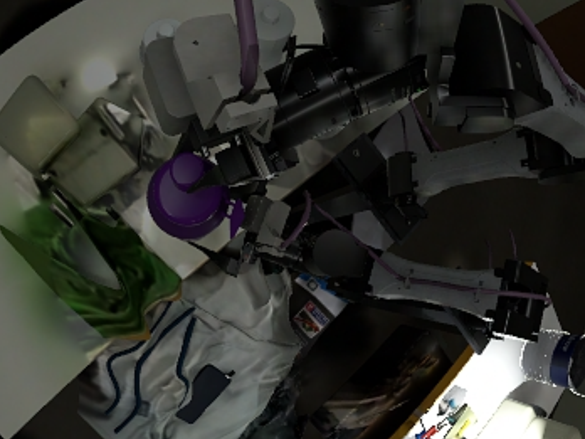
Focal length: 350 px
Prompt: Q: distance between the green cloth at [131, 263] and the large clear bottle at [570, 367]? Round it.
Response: I'd say 102 centimetres.

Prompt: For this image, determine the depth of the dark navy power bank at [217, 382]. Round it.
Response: That's 66 centimetres.

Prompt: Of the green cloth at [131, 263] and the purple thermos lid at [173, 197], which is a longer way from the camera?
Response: The green cloth lies farther out.

